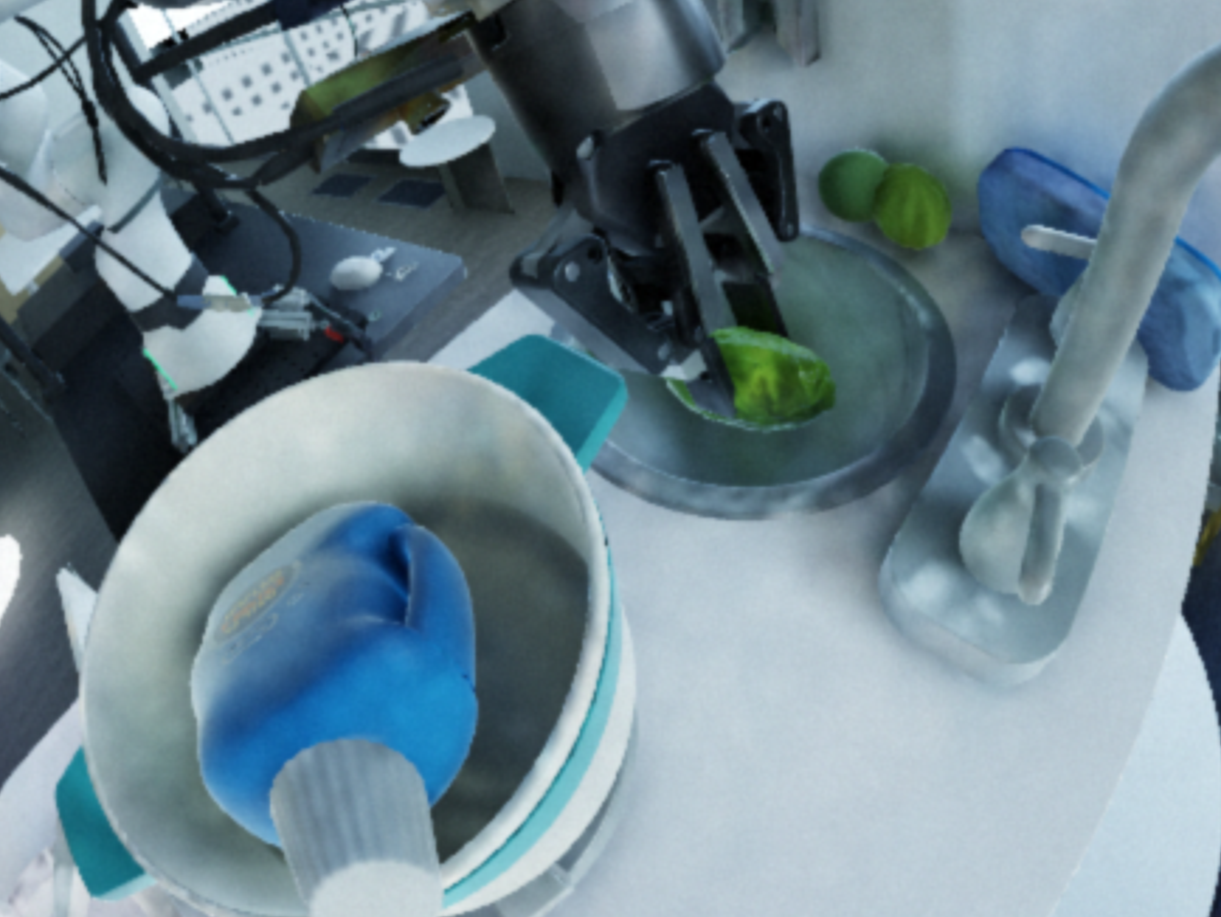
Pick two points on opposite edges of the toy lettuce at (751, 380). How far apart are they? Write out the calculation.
Actual size: about 4.0 cm
Opposite edges: (740, 427), (764, 332)
Apparent size = sqrt((764 - 740)^2 + (427 - 332)^2) = 98 px
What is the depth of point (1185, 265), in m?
0.145
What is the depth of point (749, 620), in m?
0.181
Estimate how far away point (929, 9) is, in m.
0.200
